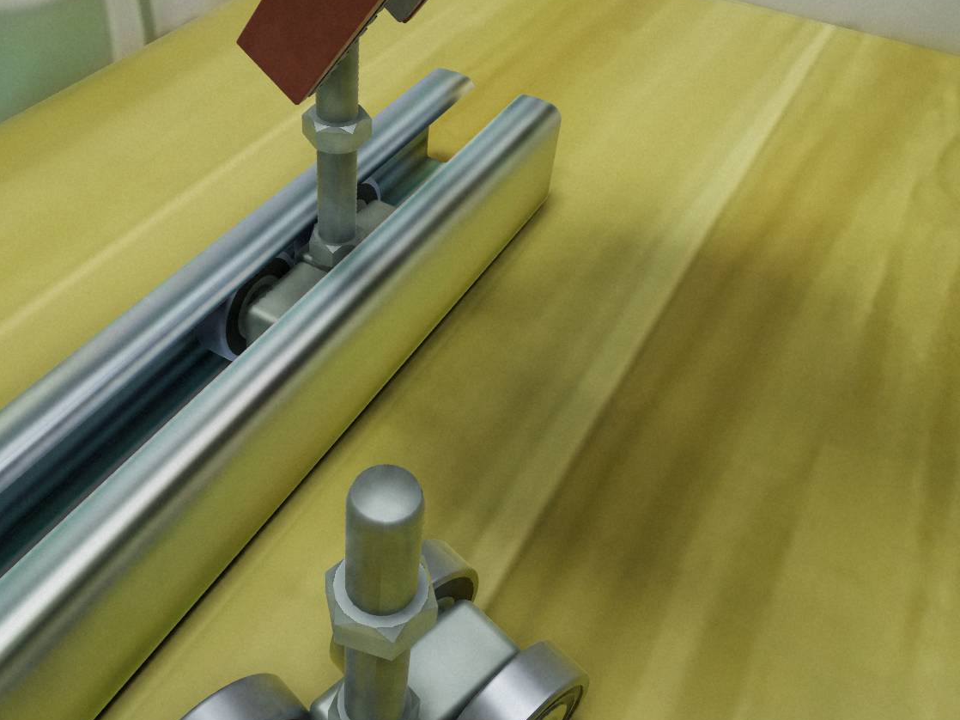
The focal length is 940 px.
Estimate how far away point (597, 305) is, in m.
0.306
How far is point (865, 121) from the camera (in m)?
0.405
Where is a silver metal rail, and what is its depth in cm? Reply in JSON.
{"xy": [153, 452], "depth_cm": 20.1}
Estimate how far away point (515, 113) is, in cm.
31.5
